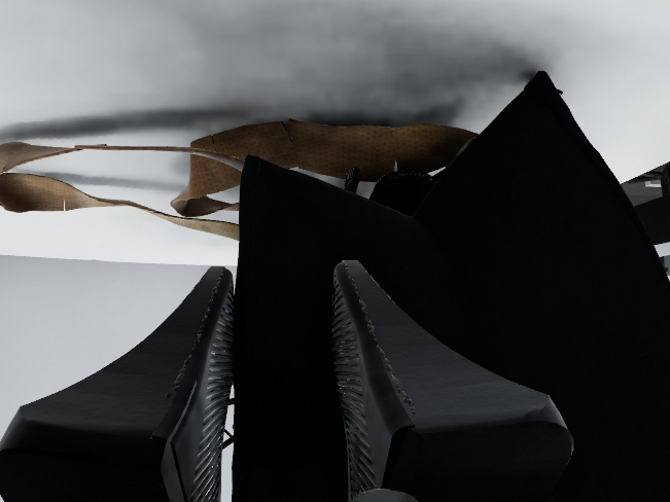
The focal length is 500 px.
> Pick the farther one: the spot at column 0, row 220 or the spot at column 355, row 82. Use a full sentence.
Between the spot at column 0, row 220 and the spot at column 355, row 82, the object deeper in the scene is the spot at column 0, row 220.
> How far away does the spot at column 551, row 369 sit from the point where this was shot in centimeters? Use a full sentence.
Along the camera's viewing axis, the spot at column 551, row 369 is 11.6 cm out.
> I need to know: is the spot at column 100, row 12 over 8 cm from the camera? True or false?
True
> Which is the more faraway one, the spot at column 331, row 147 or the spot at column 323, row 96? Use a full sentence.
Comparing how far the spot at column 331, row 147 and the spot at column 323, row 96 are from the camera, the farther is the spot at column 331, row 147.
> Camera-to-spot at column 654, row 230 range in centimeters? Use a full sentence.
The range from the camera to the spot at column 654, row 230 is 38.3 cm.
